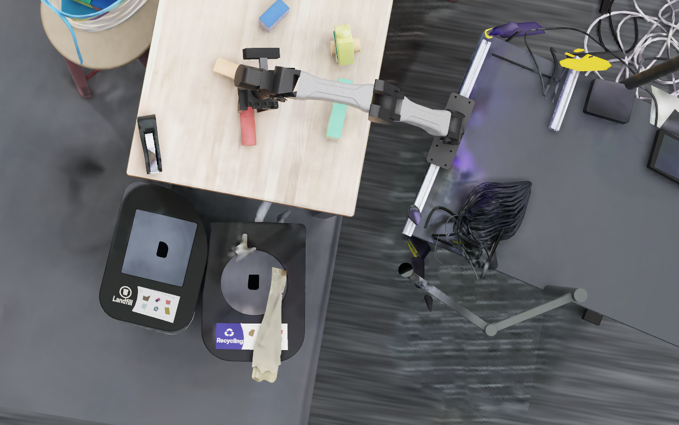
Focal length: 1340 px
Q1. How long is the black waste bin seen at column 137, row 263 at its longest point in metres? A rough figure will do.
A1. 0.4 meters or so.

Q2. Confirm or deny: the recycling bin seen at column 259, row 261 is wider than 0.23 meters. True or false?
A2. true

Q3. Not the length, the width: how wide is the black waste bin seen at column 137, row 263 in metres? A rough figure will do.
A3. Roughly 0.3 meters.

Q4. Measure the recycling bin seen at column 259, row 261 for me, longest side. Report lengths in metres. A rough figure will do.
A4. Probably 0.4 meters.

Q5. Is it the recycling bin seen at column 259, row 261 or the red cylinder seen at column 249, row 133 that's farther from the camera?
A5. The recycling bin, by depth.

